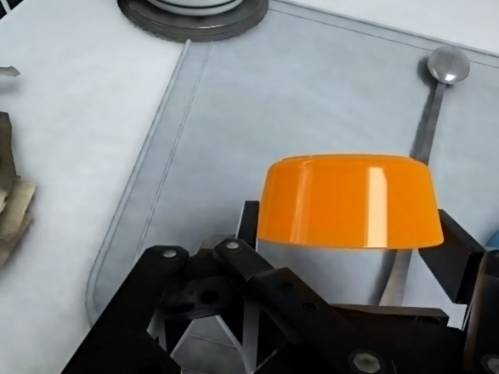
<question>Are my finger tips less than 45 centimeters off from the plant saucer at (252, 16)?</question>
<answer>yes</answer>
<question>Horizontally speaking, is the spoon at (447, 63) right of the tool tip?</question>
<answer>yes</answer>
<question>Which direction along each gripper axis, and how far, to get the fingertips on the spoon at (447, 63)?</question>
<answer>right by 12.3 centimeters, up by 5.5 centimeters and forward by 19.9 centimeters</answer>
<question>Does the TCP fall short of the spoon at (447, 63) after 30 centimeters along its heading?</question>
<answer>no</answer>
